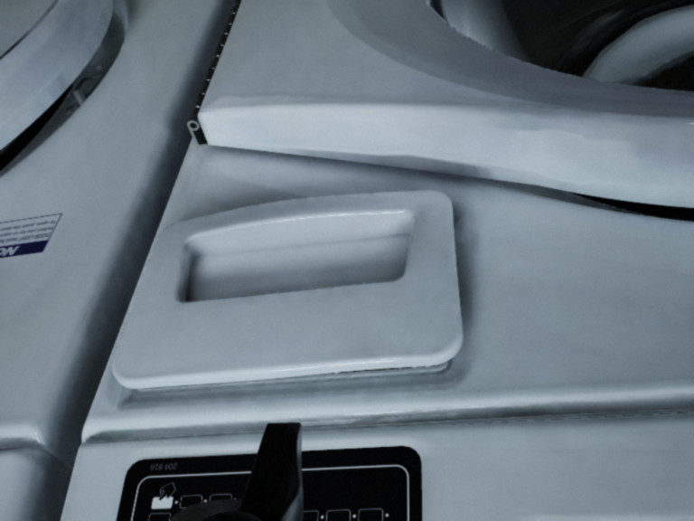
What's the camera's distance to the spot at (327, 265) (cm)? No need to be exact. 32
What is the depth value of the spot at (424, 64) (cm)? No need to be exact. 35
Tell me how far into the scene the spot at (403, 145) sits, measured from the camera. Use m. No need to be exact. 0.35
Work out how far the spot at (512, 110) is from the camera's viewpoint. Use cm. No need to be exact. 31
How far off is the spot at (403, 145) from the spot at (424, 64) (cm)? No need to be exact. 4
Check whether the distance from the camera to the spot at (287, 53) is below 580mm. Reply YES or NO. YES
